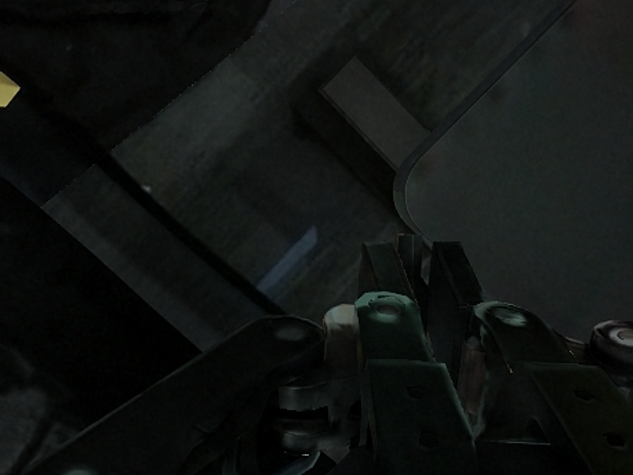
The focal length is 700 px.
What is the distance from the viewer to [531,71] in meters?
0.304

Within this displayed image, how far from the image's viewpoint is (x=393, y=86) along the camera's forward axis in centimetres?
115.1

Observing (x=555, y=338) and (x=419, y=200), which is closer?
(x=555, y=338)

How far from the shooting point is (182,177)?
3.700 feet

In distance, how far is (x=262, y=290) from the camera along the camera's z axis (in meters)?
1.170

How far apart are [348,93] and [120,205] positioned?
406 mm

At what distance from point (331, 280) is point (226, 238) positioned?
0.625 ft

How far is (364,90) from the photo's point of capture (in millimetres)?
1019

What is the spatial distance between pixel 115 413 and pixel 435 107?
1.114 metres

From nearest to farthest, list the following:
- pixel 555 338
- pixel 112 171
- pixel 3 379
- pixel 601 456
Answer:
pixel 601 456
pixel 555 338
pixel 3 379
pixel 112 171

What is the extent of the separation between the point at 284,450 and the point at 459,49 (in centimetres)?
111.3

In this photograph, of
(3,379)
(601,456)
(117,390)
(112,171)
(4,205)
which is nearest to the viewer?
(601,456)

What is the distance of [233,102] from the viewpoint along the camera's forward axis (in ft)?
3.681

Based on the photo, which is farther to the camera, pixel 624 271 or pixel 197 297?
pixel 197 297

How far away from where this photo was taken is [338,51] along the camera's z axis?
1132mm

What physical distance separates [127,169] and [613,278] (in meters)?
0.914

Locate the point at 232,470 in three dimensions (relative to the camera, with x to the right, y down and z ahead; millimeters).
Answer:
(-13, 37, 109)

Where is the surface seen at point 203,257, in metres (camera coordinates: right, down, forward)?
(-0.187, 0.033, 1.150)

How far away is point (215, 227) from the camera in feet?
3.759

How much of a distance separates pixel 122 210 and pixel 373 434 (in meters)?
1.083

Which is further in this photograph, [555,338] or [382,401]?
[555,338]

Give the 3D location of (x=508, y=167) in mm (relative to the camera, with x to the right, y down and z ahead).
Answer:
(82, -30, 308)

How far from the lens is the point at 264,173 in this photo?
45.02 inches
